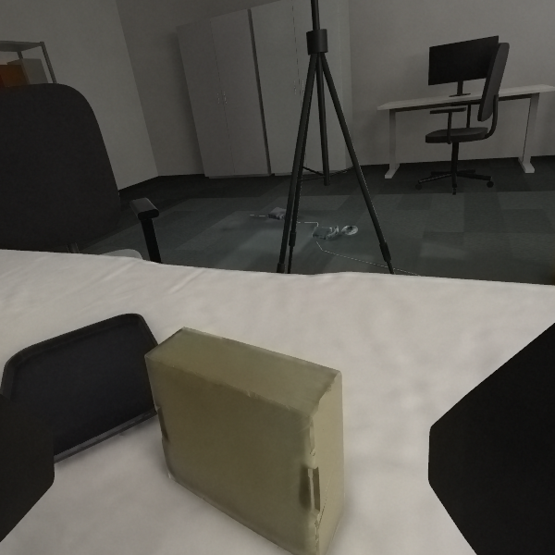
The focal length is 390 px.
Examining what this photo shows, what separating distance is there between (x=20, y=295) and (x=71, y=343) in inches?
9.60

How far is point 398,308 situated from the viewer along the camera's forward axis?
1.517 feet

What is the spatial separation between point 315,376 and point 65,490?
0.727 feet

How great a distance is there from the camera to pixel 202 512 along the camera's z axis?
26.0 cm

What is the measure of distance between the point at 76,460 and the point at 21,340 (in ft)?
0.852

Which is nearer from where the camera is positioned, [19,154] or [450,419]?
[450,419]

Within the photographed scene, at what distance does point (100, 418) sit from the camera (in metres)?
0.349

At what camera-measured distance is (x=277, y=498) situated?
0.217 metres

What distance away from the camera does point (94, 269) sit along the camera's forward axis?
0.704 metres

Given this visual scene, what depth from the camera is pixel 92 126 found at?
142.3 centimetres

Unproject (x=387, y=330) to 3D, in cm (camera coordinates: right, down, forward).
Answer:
(11.8, 5.8, 42.4)

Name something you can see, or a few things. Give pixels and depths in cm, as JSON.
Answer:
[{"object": "tall rectangular box", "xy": [237, 404], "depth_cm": 21.1}]

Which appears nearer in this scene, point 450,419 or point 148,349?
point 450,419

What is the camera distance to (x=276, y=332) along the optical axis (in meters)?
0.447

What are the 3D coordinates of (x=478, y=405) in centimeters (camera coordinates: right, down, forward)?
(3.1, 1.9, 6.0)

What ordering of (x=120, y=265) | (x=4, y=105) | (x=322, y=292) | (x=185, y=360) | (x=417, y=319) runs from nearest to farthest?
(x=185, y=360), (x=417, y=319), (x=322, y=292), (x=120, y=265), (x=4, y=105)

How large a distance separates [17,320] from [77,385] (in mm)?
237

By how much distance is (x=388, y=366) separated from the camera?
1.216 feet
